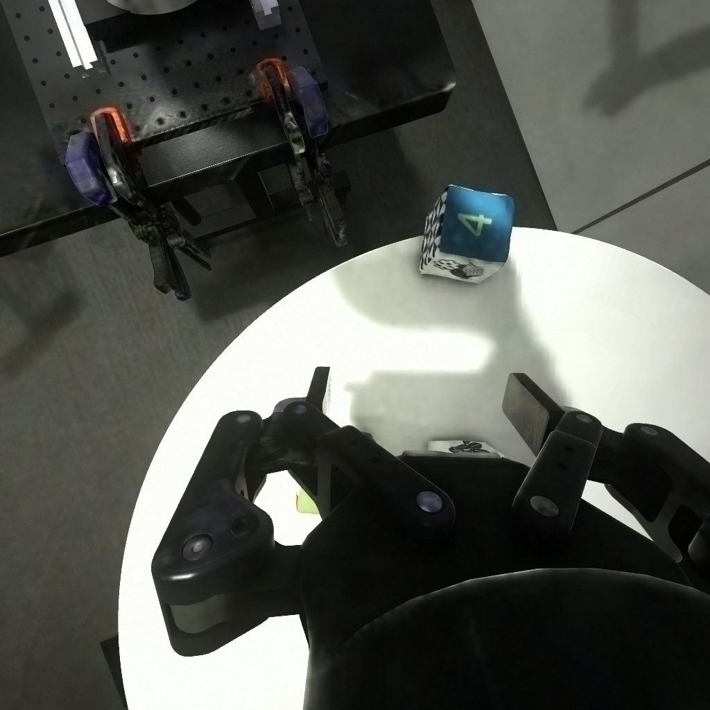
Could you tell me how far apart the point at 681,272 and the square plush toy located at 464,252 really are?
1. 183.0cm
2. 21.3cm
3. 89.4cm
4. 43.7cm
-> 3
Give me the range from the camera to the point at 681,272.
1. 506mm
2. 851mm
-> 2
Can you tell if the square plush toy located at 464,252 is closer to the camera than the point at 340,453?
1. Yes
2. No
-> 2
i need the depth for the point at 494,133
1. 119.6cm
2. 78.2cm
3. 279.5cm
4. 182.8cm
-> 1
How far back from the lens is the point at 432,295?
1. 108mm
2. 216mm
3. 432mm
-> 3
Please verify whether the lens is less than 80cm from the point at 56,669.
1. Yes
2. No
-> 2
